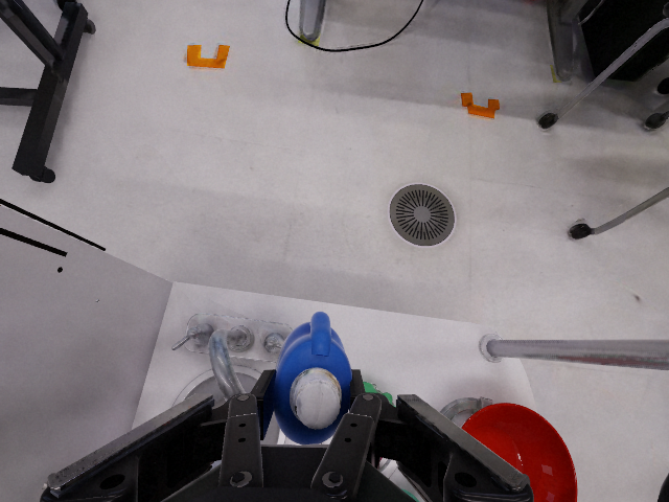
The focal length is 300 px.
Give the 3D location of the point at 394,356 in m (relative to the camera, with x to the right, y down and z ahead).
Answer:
(0.092, 0.162, 0.468)

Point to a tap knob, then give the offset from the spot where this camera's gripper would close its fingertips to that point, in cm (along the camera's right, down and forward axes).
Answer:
[201, 335], offset (-16.4, 3.1, 22.1)

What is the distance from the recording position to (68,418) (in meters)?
0.30

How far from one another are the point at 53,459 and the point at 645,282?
4.956ft

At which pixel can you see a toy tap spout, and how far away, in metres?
[226, 336], 0.333 metres

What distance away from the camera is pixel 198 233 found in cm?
93.7

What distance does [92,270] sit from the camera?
0.30m

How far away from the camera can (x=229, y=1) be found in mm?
1212

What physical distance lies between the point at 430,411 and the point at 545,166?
51.22 inches

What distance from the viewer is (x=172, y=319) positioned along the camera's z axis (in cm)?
45.7

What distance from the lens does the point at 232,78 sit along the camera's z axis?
1.11m

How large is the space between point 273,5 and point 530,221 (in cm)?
129.2

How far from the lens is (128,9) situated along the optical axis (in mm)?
1155

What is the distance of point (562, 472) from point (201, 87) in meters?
1.35

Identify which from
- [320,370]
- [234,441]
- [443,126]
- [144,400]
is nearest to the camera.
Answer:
[234,441]

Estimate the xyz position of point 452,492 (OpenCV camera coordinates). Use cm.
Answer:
(3.3, 6.7, 8.5)

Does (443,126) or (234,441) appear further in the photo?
(443,126)

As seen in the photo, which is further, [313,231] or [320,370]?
[313,231]

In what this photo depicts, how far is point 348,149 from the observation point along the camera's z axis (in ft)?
3.51
